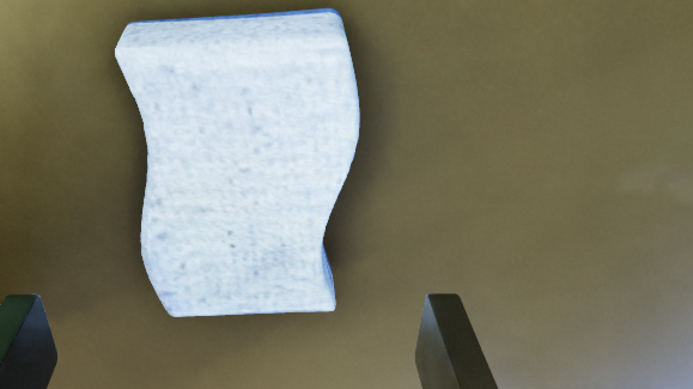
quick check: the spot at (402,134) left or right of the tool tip Right
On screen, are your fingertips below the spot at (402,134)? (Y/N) Y
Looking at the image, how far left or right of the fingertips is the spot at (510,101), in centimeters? 9 cm to the right
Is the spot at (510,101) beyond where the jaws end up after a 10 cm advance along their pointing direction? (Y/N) N
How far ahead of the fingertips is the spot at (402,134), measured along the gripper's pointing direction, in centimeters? 7 cm
